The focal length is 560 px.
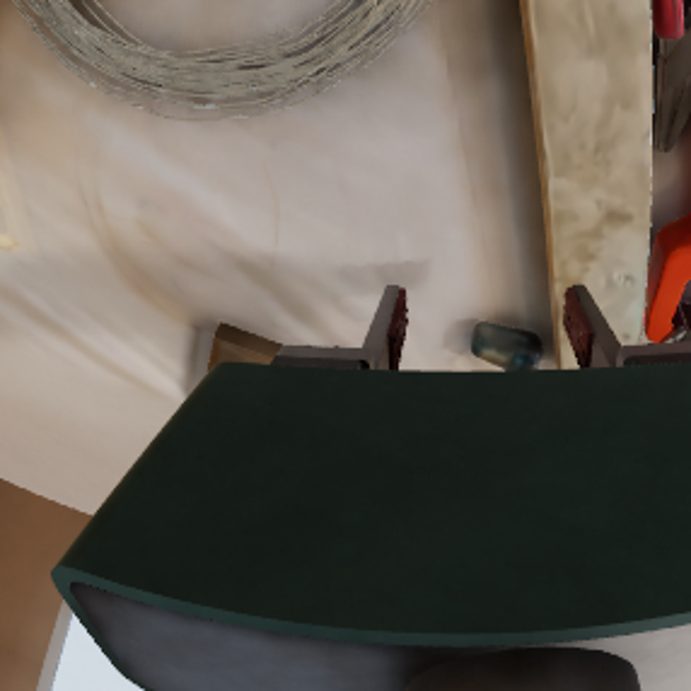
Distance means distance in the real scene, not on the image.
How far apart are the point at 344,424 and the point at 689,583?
2.83 inches

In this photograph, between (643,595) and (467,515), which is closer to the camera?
(643,595)

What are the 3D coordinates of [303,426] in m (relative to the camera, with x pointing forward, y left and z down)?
(0.116, 0.009, 0.017)

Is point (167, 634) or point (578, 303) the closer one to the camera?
point (167, 634)

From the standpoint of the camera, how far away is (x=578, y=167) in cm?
18.8

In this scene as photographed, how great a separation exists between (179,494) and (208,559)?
1.7 centimetres

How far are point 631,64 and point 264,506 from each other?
17.5 cm

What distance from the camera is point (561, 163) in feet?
0.615

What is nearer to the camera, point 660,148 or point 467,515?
point 467,515

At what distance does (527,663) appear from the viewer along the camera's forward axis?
6.6 centimetres

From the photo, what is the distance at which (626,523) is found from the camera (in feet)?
0.263

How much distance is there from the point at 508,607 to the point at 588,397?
0.193 ft

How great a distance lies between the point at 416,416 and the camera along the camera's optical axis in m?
0.116

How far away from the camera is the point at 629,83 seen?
0.159 m

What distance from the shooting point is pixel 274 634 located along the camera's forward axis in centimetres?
7.6

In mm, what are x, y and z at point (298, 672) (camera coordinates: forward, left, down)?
(81, 10, 54)

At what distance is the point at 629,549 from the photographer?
0.247 feet
